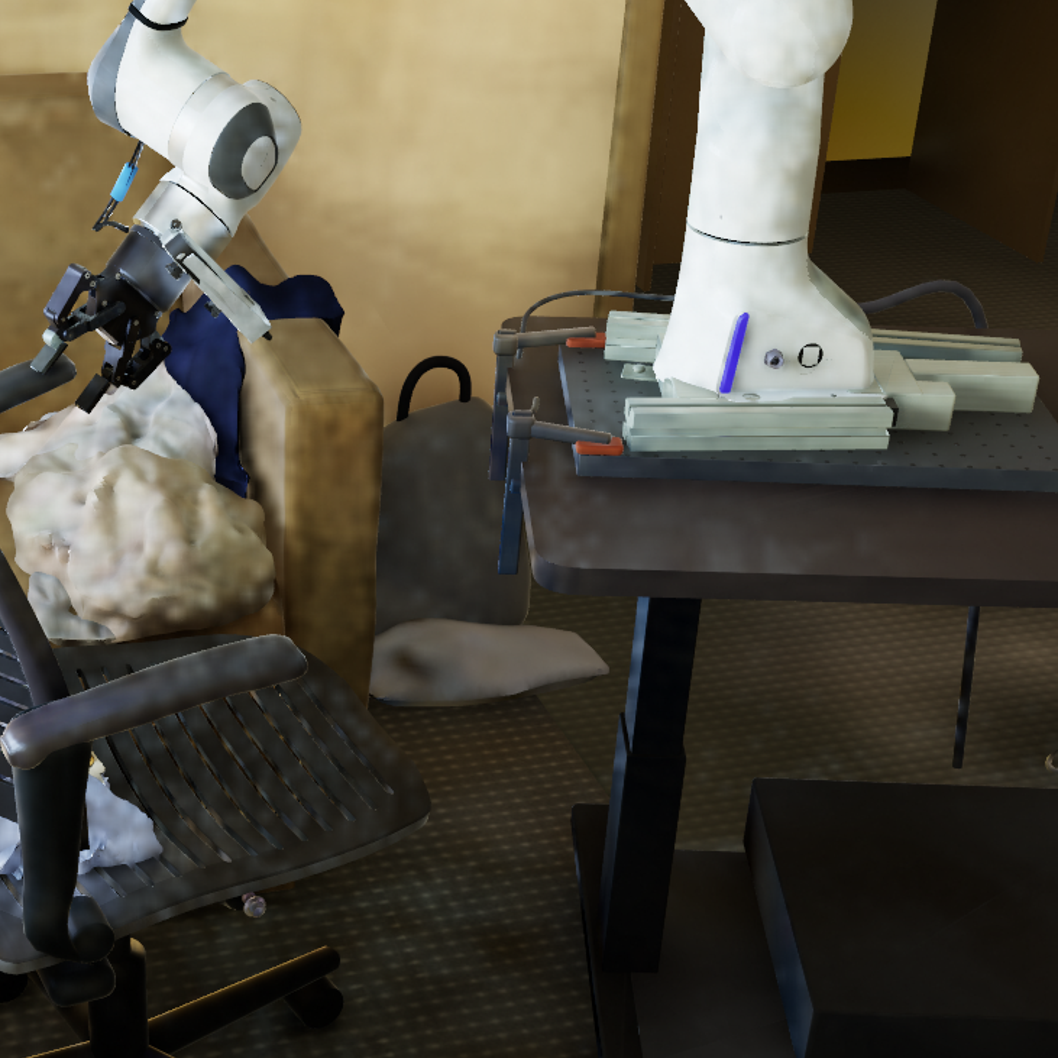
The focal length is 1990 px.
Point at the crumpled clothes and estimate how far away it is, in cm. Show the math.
Position in the image: (149, 565)
Edges: (16, 556), (264, 514)
Span in pixels = √((264 − 16)² + (556 − 514)²) = 252 px
Real span ≈ 28.3 cm
Depth = focal length × real span / span in pixels = 1990 × 28.3 / 252 = 223.5 cm
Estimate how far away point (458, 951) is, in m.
2.418
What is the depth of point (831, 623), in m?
3.172
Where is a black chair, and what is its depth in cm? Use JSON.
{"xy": [6, 931], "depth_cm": 165.8}
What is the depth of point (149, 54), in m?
1.826
